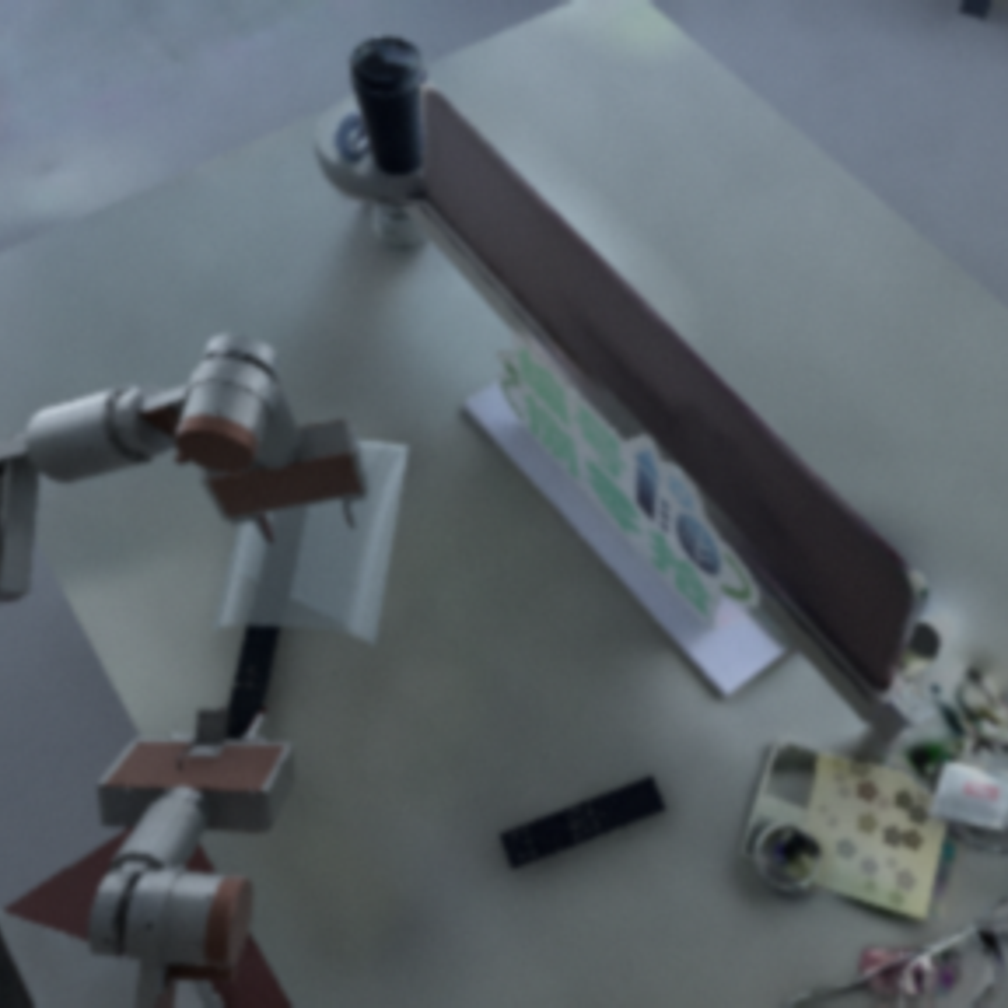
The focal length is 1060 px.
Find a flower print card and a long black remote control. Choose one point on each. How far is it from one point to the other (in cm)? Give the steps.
Flower print card: pixel (852, 799), depth ≈ 111.2 cm
Long black remote control: pixel (526, 848), depth ≈ 106.3 cm
Gap in the image plane ≈ 33.9 cm
Depth gap = 111.2 − 106.3 = 4.9 cm
Straight-line distance = √(gap in the image plane² + depth gap²) = √(33.9² + 4.9²) = 34.3 cm
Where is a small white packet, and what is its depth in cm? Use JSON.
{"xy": [971, 806], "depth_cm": 110.9}
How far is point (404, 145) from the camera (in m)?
1.279
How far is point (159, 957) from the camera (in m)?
0.797
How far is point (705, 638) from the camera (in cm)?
119.1
